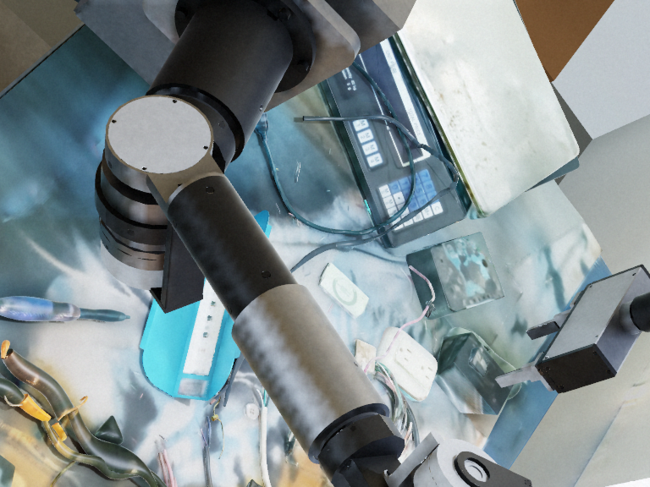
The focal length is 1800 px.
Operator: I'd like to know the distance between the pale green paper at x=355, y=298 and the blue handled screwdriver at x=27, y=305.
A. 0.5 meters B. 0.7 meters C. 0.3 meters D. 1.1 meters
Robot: A
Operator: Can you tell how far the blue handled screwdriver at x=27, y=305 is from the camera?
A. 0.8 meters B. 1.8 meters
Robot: B
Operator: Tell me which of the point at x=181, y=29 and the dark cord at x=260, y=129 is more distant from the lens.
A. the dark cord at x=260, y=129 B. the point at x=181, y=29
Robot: A
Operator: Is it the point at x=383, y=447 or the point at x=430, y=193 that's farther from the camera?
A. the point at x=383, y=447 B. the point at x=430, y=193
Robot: B
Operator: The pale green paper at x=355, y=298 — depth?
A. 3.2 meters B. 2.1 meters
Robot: B
